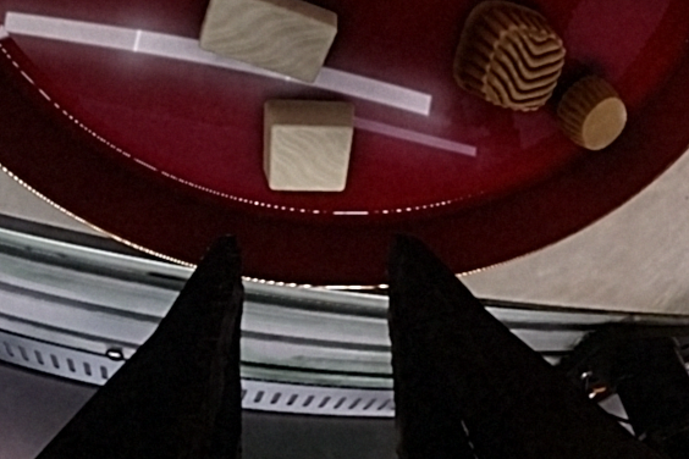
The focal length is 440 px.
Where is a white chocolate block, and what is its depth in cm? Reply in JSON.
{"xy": [299, 136], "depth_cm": 12.7}
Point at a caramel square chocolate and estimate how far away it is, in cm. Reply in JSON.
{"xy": [524, 62], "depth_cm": 10.5}
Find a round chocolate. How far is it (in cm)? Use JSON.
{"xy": [585, 117], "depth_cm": 11.6}
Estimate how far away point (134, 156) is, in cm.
14.5
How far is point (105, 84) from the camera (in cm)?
12.8
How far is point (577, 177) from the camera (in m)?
0.14
